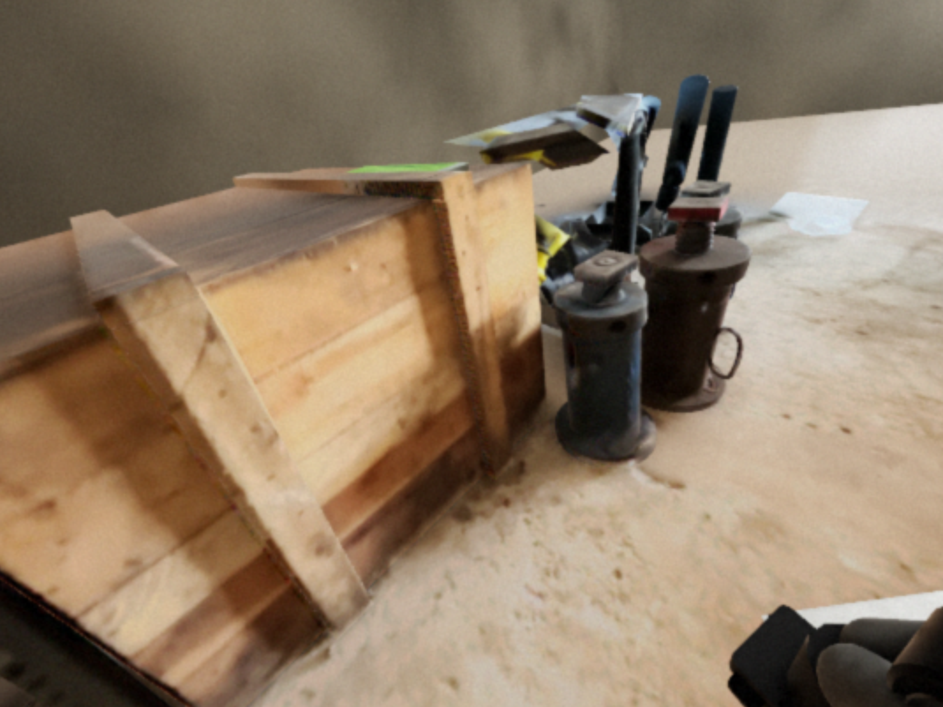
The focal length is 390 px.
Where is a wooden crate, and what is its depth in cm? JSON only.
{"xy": [267, 378], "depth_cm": 30.1}
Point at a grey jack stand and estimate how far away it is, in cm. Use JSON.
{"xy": [591, 330], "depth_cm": 46.5}
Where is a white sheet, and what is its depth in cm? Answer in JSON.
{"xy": [804, 212], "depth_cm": 111.3}
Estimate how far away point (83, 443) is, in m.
0.235
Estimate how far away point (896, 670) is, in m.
0.181
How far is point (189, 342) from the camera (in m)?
0.242
